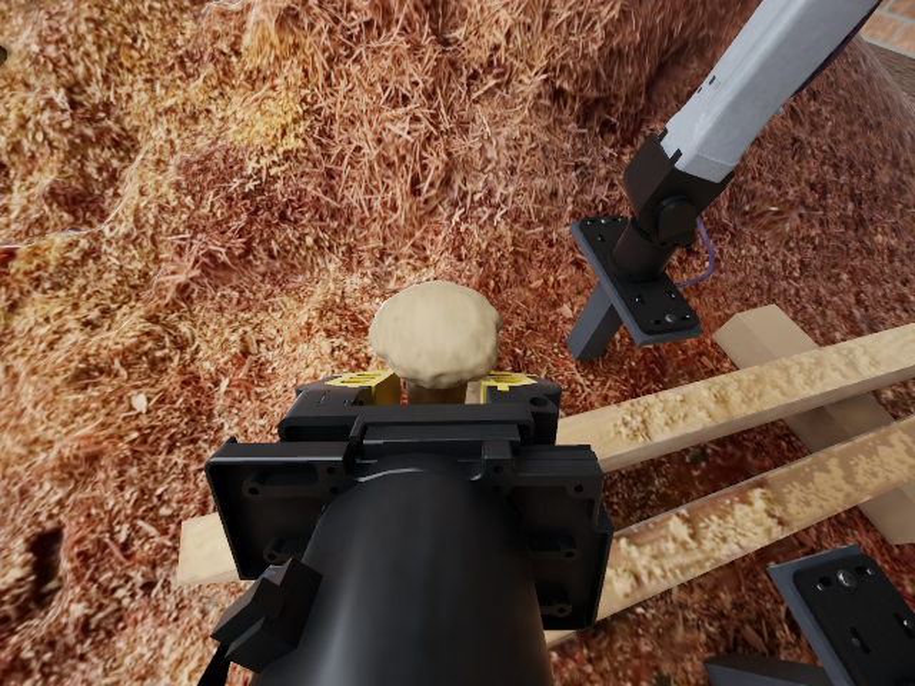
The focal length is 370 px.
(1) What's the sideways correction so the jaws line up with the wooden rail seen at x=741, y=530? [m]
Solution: 0.246 m right
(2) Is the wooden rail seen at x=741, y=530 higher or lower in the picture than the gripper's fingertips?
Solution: lower
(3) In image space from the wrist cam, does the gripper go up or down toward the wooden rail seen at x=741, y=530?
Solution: down
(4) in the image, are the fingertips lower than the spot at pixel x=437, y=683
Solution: no
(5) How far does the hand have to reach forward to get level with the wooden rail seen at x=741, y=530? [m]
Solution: roughly 0.057 m
